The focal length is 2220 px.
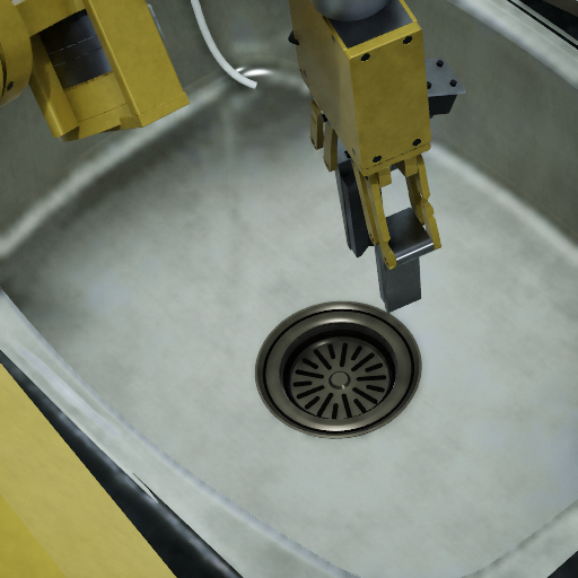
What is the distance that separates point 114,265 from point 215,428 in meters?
0.17

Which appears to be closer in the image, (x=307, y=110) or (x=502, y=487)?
(x=502, y=487)

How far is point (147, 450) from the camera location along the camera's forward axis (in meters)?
1.39

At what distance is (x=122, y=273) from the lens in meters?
1.70

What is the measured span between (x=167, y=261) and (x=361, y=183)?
1.763 ft

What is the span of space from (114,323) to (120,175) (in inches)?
5.47

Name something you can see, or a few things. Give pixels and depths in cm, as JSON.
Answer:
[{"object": "white cord", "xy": [233, 73], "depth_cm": 178.1}]

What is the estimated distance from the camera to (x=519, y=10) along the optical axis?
5.214 feet

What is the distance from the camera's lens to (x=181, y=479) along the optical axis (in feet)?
4.53

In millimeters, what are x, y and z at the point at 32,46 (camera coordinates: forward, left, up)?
(1184, 137, 129)

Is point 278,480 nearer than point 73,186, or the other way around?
point 278,480

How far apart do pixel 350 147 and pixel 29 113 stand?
0.57 m

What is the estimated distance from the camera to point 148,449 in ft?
4.57

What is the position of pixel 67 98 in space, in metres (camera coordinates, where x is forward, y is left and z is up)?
(1.202, 0.120, 0.103)

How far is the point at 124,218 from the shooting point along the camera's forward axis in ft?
5.69

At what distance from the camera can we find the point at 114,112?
119.9 cm

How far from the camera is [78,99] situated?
1199 mm

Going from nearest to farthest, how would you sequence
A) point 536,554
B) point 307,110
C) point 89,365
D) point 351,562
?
point 536,554, point 351,562, point 89,365, point 307,110
